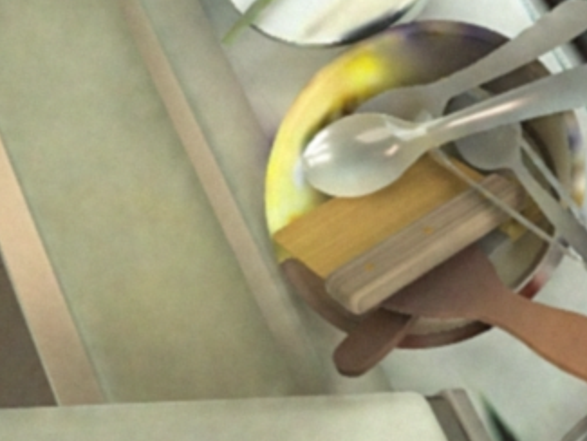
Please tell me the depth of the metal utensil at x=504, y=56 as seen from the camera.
57.1 cm

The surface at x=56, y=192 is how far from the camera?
50.0 cm

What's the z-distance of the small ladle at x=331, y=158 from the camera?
63.4 cm

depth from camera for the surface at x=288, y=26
63.0 cm

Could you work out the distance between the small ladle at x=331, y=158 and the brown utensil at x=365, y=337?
11.4 cm

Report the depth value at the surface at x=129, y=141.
58.3 cm

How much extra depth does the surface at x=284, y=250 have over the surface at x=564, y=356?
11.1 cm

